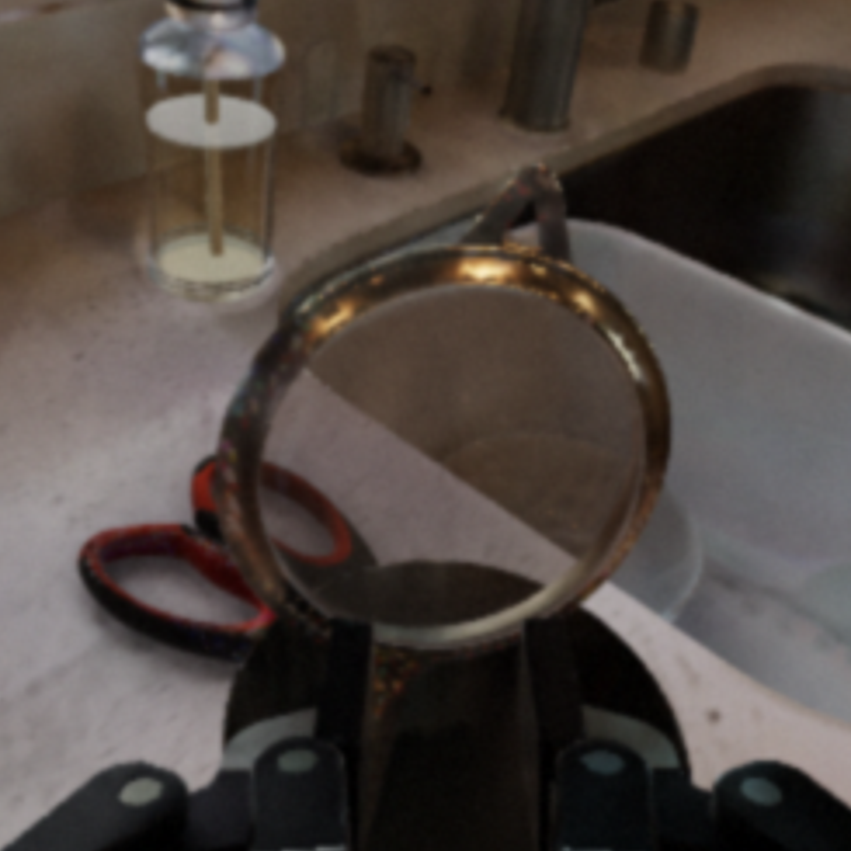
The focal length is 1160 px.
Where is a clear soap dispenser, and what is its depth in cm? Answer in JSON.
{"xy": [224, 105], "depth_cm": 51.1}
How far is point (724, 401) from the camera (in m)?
0.75
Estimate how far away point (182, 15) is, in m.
0.50
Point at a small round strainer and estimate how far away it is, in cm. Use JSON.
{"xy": [536, 425], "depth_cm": 17.7}
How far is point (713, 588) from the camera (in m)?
0.76
